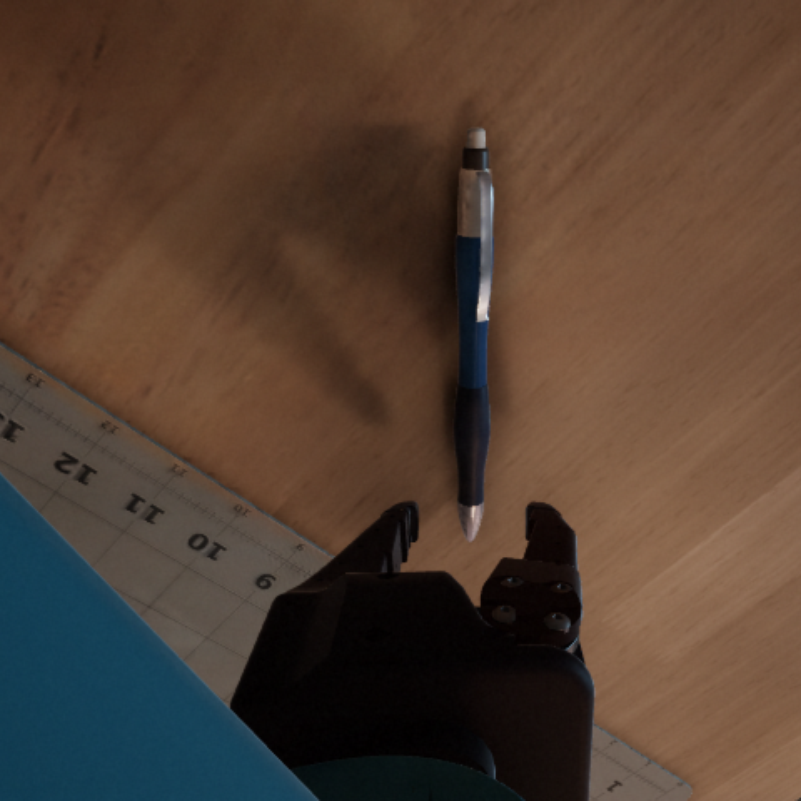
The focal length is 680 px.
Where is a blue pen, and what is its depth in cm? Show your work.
Location: (469, 394)
Edge pixels: (469, 542), (476, 128)
Span in pixels = sqrt((476 - 469)^2 + (542 - 128)^2) = 414 px
Real span: about 13.6 cm
Depth = focal length * real span / span in pixels = 680 * 13.6 / 414 = 22.3 cm
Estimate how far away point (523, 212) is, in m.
0.20
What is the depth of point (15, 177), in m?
0.19
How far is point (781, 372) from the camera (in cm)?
23.2
